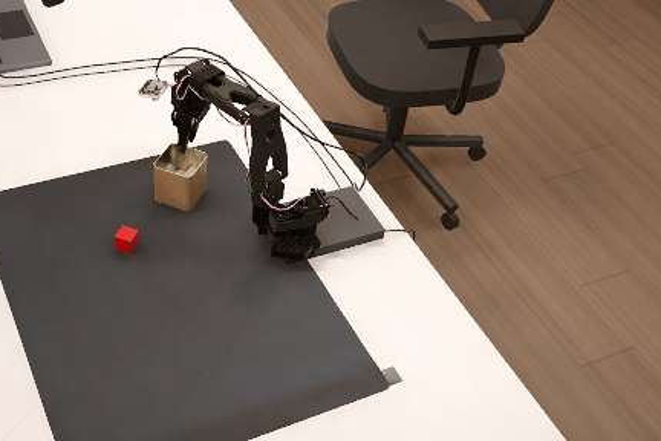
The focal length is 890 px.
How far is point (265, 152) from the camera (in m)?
1.408
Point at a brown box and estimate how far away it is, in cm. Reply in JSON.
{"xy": [170, 189], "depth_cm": 156.7}
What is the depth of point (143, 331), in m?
1.386
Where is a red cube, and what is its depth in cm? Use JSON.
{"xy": [130, 241], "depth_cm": 148.3}
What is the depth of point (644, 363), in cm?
238.8
